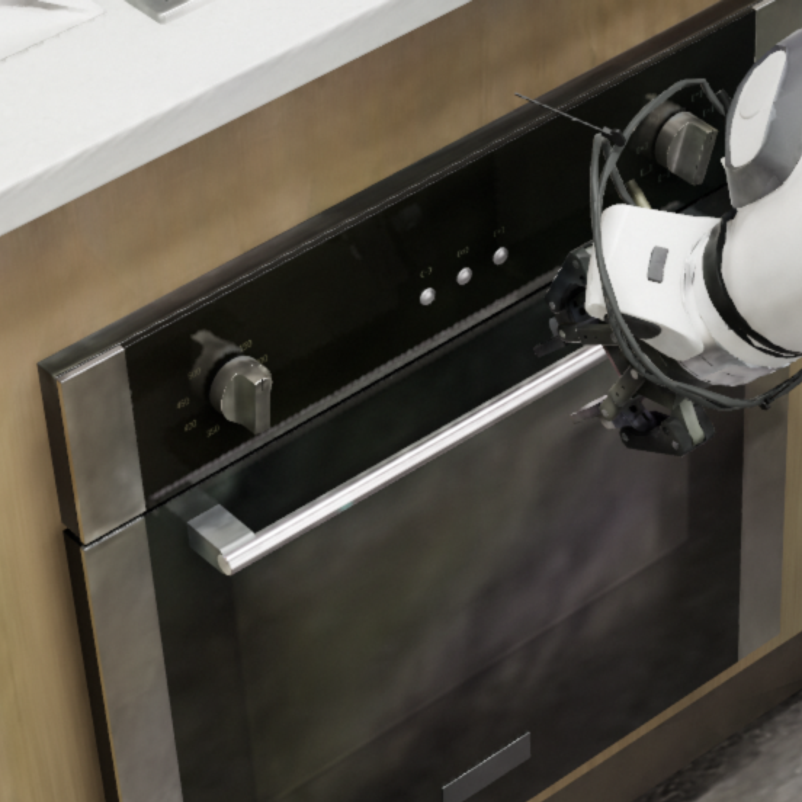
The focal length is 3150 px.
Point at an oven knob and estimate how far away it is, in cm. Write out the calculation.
Position in the image: (234, 379)
Edge pixels: (238, 423), (240, 354)
Span in the image = √((240 − 238)² + (423 − 354)²) = 69 px
True span ≈ 4.1 cm
Distance from the camera = focal length × true span / span in the image = 3150 × 4.1 / 69 = 187.2 cm
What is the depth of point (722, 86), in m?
2.028
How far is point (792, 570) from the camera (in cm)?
242.3
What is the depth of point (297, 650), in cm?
202.7
